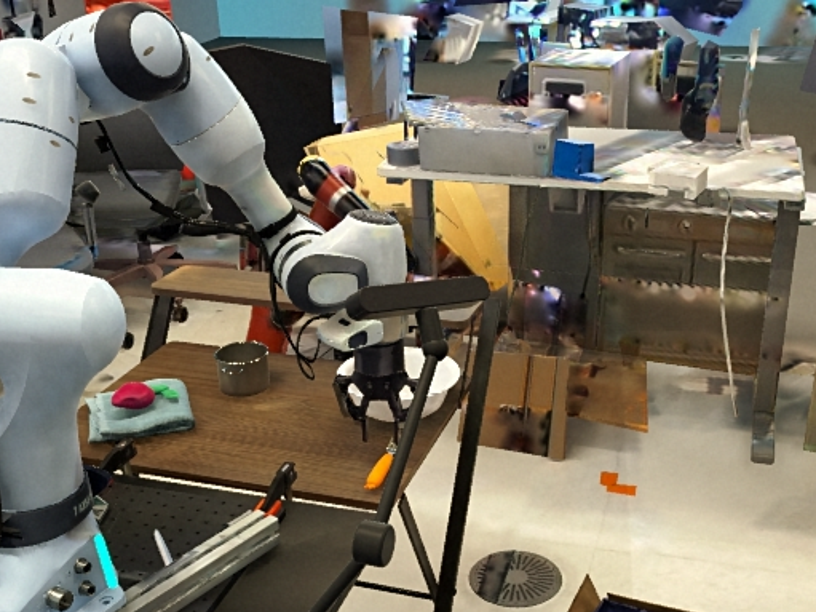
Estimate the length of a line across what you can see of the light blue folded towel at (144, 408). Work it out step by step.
Real size ≈ 16.7 cm
Edge pixels: (89, 416), (189, 402)
Size in pixels = √((189 - 89)² + (416 - 402)²) = 101 px
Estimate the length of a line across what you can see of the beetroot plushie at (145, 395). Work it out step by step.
Real size ≈ 10.9 cm
Edge pixels: (111, 395), (178, 395)
Size in pixels = 178 - 111 = 67 px
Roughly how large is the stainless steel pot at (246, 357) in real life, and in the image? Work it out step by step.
Real size ≈ 8.9 cm
Edge pixels: (217, 370), (268, 367)
Size in pixels = √((268 - 217)² + (370 - 367)²) = 51 px
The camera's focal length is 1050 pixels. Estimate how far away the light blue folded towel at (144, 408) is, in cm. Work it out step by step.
Depth = focal length × real size / size in pixels = 1050 × 16.7 / 101 = 173.6 cm
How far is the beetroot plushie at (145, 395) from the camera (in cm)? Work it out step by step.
Depth = focal length × real size / size in pixels = 1050 × 10.9 / 67 = 170.8 cm
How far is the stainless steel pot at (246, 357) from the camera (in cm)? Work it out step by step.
Depth = focal length × real size / size in pixels = 1050 × 8.9 / 51 = 183.2 cm
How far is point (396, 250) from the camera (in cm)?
143.8
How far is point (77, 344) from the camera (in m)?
1.02
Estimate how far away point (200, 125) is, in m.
1.26
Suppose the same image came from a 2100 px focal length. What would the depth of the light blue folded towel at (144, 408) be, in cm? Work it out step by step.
Depth = focal length × real size / size in pixels = 2100 × 16.7 / 101 = 347.2 cm
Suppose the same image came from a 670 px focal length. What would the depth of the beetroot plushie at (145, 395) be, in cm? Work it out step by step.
Depth = focal length × real size / size in pixels = 670 × 10.9 / 67 = 109.0 cm
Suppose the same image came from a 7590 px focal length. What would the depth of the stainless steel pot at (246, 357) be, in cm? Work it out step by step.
Depth = focal length × real size / size in pixels = 7590 × 8.9 / 51 = 1324.5 cm
